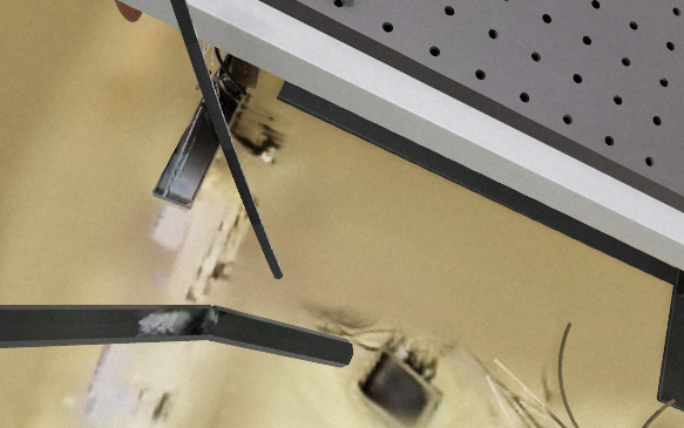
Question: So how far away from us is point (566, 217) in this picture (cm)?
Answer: Approx. 112.0cm.

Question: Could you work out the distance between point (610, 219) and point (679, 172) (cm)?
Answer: Approx. 4.8cm.

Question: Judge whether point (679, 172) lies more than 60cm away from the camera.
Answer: No.

